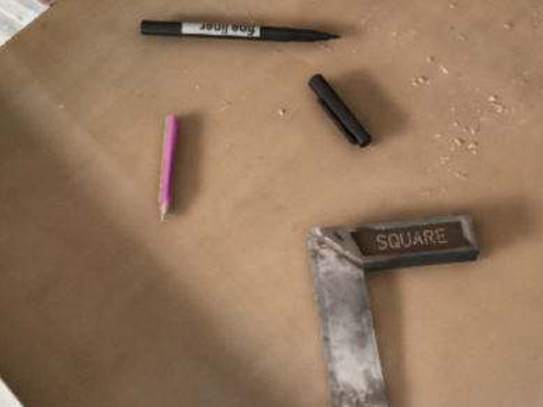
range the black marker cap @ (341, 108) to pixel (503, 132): 11.0 cm
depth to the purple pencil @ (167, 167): 76.6 cm
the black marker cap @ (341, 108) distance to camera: 78.7 cm
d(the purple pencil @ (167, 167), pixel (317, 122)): 10.7 cm
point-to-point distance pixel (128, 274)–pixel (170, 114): 12.4 cm
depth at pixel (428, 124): 79.6 cm
